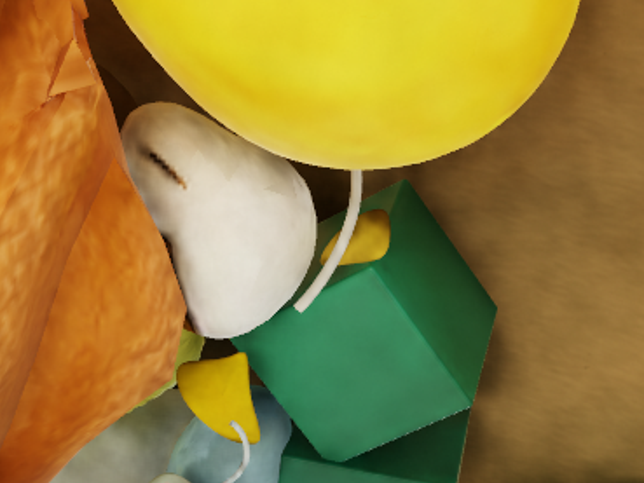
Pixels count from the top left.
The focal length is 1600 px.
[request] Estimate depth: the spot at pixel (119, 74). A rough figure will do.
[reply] 27 cm.
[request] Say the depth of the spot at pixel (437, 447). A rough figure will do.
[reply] 27 cm.
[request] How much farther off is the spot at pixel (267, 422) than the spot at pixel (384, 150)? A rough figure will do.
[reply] 6 cm.
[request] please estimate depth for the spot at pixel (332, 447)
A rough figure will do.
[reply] 26 cm.
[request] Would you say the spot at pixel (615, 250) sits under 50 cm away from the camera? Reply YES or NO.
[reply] YES.
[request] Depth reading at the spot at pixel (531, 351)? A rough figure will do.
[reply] 28 cm.
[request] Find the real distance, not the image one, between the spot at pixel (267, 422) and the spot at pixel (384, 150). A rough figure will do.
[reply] 7 cm.
